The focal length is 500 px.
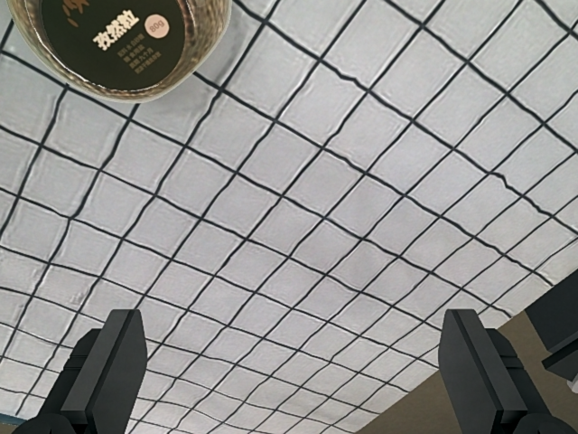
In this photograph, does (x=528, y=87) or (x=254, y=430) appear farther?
(x=254, y=430)

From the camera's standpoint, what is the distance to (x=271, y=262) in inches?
15.51

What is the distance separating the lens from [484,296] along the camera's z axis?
43.8 centimetres

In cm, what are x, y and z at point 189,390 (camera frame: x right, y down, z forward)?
(-10.0, 17.3, 49.8)

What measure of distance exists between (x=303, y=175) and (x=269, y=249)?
7.1cm

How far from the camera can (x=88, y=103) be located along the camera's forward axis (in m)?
0.30

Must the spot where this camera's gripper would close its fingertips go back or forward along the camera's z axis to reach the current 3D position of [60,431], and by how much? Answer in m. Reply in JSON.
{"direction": "back", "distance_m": 0.049}

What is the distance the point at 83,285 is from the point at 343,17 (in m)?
0.28

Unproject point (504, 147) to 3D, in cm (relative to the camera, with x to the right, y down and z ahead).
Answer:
(14.7, -4.7, 34.0)

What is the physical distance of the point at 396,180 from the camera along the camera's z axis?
1.153 ft

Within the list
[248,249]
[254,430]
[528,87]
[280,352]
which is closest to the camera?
[528,87]

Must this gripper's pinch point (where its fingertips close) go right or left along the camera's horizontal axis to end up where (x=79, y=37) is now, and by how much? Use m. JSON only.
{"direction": "left", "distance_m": 0.086}

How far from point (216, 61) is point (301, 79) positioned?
0.05 m

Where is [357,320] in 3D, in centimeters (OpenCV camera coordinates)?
(6.1, 9.2, 44.6)

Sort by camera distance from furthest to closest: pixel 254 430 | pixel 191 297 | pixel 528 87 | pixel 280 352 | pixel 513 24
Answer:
1. pixel 254 430
2. pixel 280 352
3. pixel 191 297
4. pixel 528 87
5. pixel 513 24

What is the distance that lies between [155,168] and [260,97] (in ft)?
0.28

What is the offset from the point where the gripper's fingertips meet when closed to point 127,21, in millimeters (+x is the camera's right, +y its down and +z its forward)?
(-66, -109, 51)

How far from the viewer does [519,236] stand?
39.6cm

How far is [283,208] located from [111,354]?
0.25 m

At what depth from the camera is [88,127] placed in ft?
1.01

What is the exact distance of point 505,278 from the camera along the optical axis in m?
0.43

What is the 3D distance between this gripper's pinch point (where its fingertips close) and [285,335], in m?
0.31

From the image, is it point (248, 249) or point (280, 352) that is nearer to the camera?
point (248, 249)

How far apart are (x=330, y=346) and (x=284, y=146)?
0.22m

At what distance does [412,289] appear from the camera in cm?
42.5

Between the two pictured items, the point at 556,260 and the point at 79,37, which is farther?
the point at 556,260

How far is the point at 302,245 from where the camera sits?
0.38 meters
